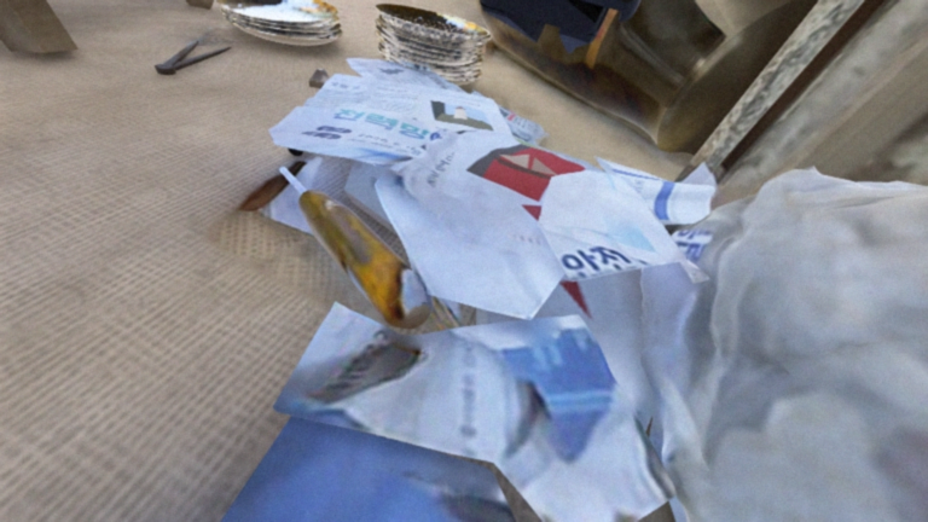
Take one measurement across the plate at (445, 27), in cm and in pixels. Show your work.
Actual size ≈ 18.4 cm
Edges: (377, 10), (485, 37)
Size in the image = √((485 − 377)² + (37 − 10)²) = 111 px
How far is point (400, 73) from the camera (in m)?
0.492
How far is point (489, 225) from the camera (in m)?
0.197
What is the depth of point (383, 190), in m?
0.202
